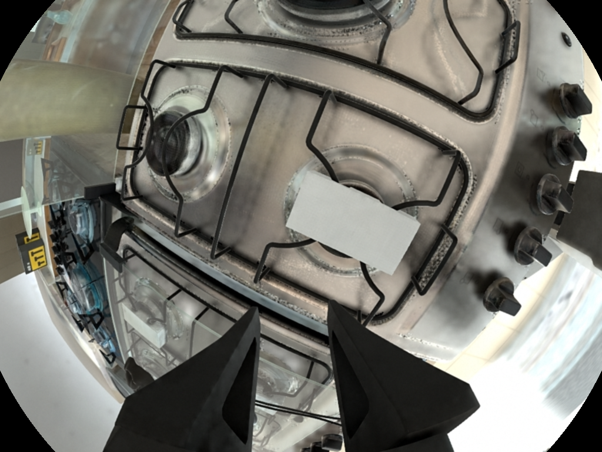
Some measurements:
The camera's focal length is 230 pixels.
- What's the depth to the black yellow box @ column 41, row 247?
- 33.3 inches.
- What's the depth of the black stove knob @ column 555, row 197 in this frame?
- 4.6 inches.
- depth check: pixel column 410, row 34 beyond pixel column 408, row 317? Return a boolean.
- False
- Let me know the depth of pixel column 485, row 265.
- 7.1 inches.
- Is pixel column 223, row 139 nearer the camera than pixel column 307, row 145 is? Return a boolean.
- False
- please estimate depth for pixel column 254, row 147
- 8.5 inches.
